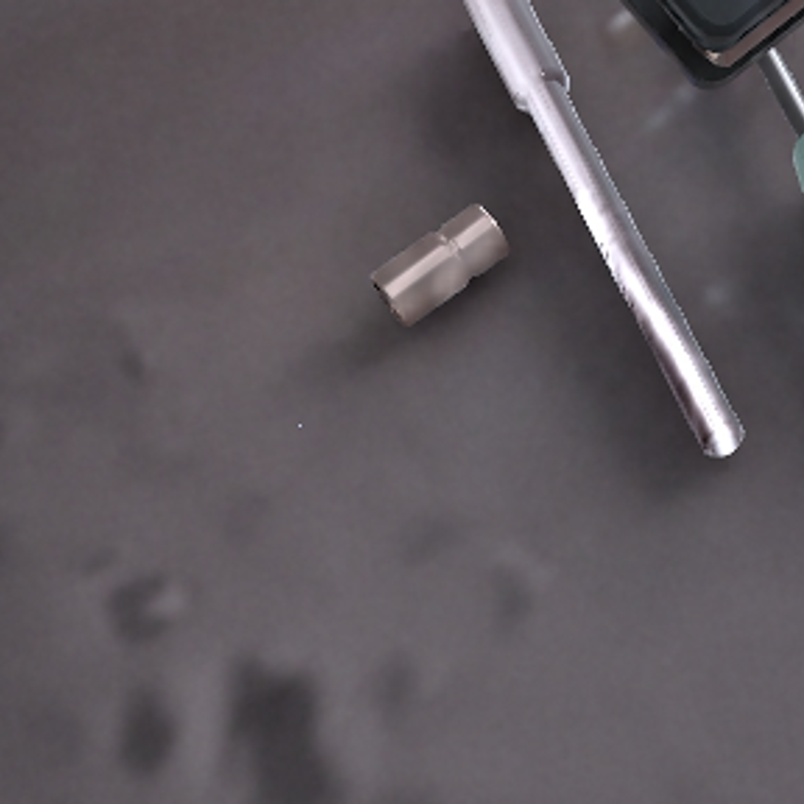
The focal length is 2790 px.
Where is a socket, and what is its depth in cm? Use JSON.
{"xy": [406, 283], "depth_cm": 52.7}
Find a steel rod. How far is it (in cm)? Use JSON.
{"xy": [506, 34], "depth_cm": 55.7}
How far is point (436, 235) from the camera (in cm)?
53.1
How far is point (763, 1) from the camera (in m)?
0.360
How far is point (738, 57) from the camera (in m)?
0.370
